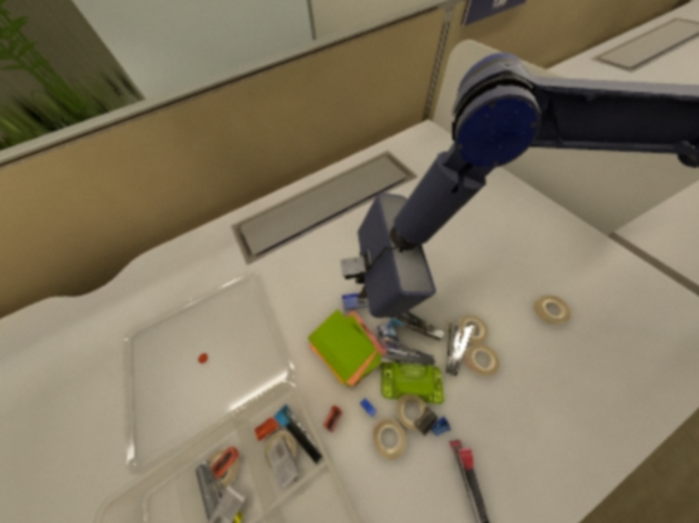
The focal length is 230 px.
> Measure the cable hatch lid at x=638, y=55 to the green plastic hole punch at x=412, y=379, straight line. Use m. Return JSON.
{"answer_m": 1.365}
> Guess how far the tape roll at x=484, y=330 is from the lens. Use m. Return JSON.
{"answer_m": 0.421}
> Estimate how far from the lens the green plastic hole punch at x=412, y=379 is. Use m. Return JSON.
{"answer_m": 0.379}
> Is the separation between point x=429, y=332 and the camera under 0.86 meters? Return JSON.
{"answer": true}
